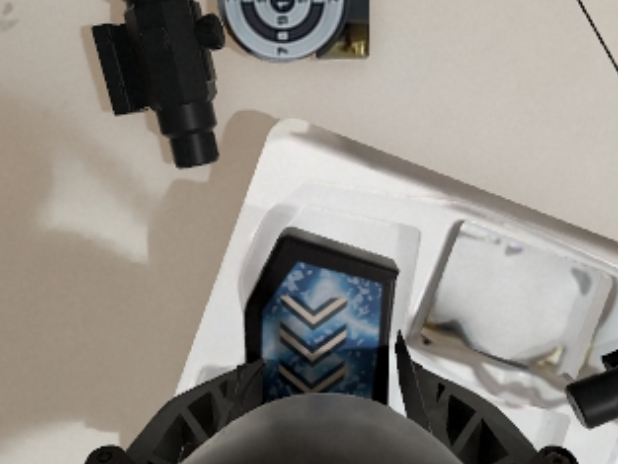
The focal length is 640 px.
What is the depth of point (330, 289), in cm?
18.0
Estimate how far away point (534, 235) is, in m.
0.240
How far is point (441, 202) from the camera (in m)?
0.238
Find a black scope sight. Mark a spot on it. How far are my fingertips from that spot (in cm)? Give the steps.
Where the fingertips would meet: pixel (332, 349), depth ≈ 19.8 cm
Black scope sight: pixel (174, 68), depth ≈ 22.9 cm
Ahead = object depth - fingertip depth = 22.9 - 19.8 = 3.1 cm
Right of the fingertips ≈ -5.7 cm
Down from the fingertips ≈ -9.6 cm
Distance = sqrt(ahead^2 + right^2 + down^2) = sqrt(3.1^2 + (-5.7)^2 + (-9.6)^2) = 11.6 cm
